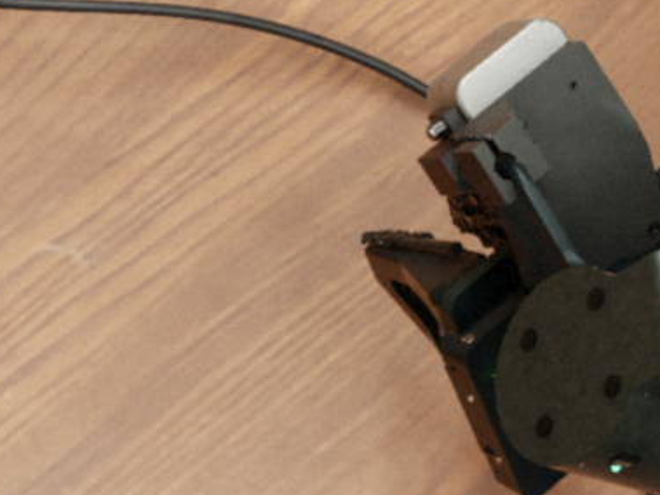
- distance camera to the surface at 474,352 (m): 1.3
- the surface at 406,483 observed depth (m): 1.5
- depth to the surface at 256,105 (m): 1.6
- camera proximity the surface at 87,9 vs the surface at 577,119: surface at 577,119
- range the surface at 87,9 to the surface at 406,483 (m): 0.2
